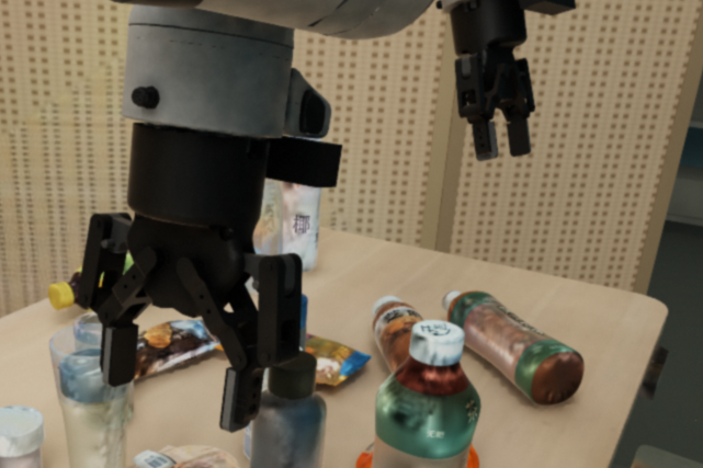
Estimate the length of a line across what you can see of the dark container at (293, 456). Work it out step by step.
Actual size ≈ 5.9 cm
Opposite edges: (250, 454), (323, 458)
Apparent size = sqrt((323 - 250)^2 + (458 - 454)^2) = 73 px
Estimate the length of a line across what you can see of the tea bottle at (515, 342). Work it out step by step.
Actual size ≈ 5.8 cm
Opposite edges: (498, 369), (528, 324)
Apparent size = sqrt((528 - 498)^2 + (369 - 324)^2) = 54 px
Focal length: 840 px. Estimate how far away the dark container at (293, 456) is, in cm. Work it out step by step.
Depth = focal length * actual size / apparent size = 840 * 5.9 / 73 = 67.9 cm
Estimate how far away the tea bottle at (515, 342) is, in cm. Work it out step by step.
Depth = focal length * actual size / apparent size = 840 * 5.8 / 54 = 90.2 cm
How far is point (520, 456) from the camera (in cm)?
79.0
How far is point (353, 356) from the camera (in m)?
0.92
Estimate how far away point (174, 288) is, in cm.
47.5
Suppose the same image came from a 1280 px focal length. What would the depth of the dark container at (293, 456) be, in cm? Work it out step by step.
Depth = focal length * actual size / apparent size = 1280 * 5.9 / 73 = 103.5 cm
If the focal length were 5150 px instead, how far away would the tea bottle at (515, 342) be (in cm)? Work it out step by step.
Depth = focal length * actual size / apparent size = 5150 * 5.8 / 54 = 553.1 cm
